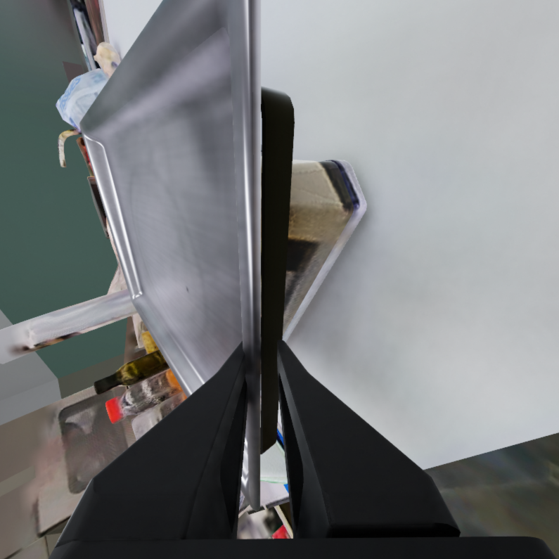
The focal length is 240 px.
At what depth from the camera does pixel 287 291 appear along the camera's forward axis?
0.187 metres

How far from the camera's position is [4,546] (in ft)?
1.008

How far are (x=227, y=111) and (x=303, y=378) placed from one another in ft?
0.316

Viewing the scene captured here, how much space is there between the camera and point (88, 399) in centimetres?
47.0

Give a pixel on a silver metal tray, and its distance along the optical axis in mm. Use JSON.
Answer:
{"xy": [164, 138], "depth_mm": 139}

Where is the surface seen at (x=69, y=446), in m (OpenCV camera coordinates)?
(-0.405, 0.324, 0.408)

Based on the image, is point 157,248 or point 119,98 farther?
point 157,248

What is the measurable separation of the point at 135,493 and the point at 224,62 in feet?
0.345

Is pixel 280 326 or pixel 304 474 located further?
pixel 280 326

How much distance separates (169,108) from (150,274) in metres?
0.208

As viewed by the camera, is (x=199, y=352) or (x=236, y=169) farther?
(x=199, y=352)

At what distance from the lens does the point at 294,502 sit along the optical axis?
7.2cm

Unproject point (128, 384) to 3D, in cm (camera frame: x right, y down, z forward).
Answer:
(-30.8, 21.6, 44.7)

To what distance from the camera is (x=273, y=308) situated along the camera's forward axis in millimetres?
110

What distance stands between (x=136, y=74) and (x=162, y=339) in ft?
0.813

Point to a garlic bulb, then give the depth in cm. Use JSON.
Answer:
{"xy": [107, 55], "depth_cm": 43.3}

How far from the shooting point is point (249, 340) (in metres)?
0.084

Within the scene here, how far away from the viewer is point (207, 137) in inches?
4.07

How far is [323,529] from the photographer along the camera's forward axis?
0.036 m
